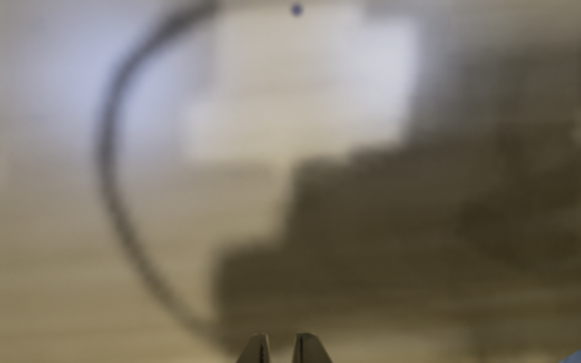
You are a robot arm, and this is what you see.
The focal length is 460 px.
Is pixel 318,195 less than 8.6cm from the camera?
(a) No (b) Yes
a
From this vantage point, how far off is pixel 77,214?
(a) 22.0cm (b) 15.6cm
b
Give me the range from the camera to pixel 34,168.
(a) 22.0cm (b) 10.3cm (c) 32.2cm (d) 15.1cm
d
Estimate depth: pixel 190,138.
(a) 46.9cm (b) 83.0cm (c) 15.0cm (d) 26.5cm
c
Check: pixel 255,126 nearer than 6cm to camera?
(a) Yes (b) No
b
